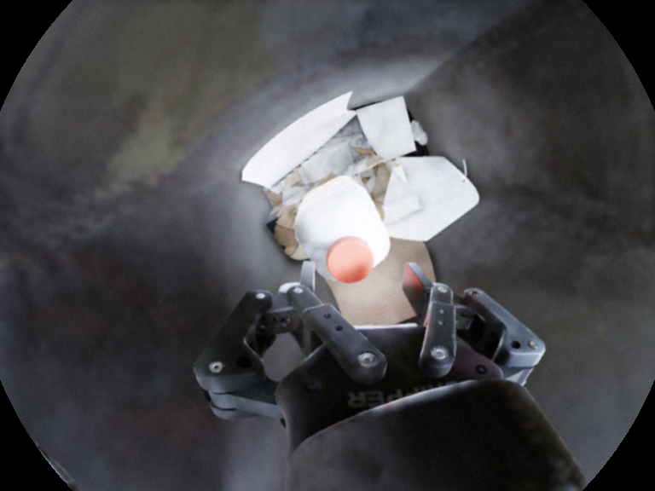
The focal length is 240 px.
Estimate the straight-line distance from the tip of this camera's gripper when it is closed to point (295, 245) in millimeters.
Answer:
229

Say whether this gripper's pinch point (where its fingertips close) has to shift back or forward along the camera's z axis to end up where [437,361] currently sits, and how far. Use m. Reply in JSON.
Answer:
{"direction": "back", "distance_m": 0.104}

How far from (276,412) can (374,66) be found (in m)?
0.294

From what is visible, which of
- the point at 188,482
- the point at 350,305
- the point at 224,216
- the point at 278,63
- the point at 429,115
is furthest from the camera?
the point at 429,115

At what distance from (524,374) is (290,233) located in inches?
13.80

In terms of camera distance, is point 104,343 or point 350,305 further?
point 350,305

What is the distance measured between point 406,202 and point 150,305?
1.147ft

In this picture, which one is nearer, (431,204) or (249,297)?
(249,297)

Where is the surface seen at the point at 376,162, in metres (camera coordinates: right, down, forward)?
(0.075, -0.127, 0.353)

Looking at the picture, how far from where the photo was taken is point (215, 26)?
69 millimetres

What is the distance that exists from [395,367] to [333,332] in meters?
0.025

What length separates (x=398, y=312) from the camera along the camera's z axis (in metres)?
0.204

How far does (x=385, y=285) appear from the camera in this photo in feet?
0.807

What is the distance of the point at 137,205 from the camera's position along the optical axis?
13.6 cm

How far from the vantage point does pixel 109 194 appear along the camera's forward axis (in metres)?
0.105

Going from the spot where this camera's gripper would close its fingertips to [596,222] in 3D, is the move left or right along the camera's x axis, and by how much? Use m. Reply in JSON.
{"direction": "right", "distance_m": 0.222}

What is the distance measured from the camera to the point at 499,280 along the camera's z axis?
6.75 inches

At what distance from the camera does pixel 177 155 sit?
0.499 ft

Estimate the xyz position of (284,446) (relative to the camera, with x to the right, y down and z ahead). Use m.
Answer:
(-0.031, 0.146, 0.134)

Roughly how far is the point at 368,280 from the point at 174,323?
201 millimetres

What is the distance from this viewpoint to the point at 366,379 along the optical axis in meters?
0.065

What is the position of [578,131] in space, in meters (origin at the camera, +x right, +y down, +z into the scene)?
(0.219, -0.099, 0.113)

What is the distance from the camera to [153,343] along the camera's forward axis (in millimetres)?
119

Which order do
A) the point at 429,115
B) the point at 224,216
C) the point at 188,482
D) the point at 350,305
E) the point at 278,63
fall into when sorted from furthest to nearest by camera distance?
1. the point at 429,115
2. the point at 224,216
3. the point at 350,305
4. the point at 278,63
5. the point at 188,482

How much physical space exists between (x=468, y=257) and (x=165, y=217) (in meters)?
0.282

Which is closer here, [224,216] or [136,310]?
[136,310]

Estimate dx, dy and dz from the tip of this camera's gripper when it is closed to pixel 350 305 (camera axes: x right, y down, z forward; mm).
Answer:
(2, 44, 76)
